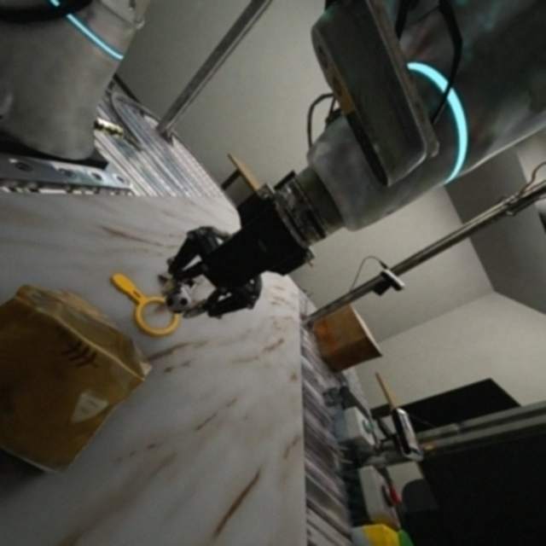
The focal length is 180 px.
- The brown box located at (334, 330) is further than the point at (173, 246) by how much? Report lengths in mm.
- 365 mm
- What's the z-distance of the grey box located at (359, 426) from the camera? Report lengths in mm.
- 466 mm
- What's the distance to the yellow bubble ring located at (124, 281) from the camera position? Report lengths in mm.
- 261 mm
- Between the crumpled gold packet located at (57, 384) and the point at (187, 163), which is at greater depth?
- The point at (187, 163)
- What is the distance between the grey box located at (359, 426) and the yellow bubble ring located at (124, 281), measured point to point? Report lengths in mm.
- 616 mm
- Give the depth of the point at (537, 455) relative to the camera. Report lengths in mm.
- 443 mm
